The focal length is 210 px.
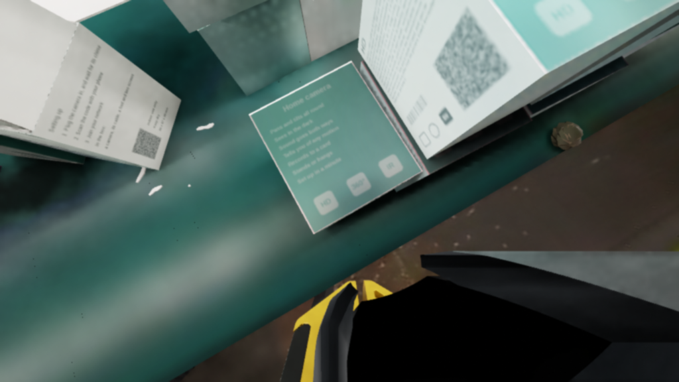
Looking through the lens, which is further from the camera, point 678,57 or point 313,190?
point 678,57

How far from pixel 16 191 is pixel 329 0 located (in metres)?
0.396

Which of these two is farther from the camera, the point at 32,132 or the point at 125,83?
the point at 125,83

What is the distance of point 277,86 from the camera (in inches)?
9.84

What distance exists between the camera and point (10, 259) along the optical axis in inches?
8.80

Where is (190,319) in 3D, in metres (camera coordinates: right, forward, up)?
(-0.152, 0.214, -0.132)

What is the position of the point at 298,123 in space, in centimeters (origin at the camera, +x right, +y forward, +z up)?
(-3.0, 15.2, 4.9)

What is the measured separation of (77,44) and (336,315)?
26.2cm

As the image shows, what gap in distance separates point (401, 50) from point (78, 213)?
0.356m

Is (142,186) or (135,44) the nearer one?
(142,186)

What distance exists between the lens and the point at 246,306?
21.5cm

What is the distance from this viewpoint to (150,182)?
23.4 centimetres

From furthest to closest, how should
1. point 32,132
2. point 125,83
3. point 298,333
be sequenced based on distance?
point 125,83, point 32,132, point 298,333

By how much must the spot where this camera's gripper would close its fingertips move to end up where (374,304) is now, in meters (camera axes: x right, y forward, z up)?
(-0.008, -0.094, 0.040)

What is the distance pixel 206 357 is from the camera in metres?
0.208

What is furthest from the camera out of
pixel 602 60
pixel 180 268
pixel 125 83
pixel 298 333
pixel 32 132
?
pixel 180 268

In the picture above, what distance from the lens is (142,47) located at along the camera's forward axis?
259 mm

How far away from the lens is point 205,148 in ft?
0.786

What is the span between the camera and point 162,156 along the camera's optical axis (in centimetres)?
23.8

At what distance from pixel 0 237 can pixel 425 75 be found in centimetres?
44.2

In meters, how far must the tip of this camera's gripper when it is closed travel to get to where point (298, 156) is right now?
0.092

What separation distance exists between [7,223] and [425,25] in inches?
17.23

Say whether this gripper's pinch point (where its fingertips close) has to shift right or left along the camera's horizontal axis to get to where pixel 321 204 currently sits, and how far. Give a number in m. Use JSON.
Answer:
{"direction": "left", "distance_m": 0.022}

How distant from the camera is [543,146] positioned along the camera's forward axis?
23.7 centimetres

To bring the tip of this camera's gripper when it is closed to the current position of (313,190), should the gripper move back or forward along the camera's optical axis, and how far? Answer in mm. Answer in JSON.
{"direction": "forward", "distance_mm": 35}

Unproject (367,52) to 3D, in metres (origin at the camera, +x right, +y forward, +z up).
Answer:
(0.020, 0.149, 0.098)

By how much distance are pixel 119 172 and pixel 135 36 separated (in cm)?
17.5
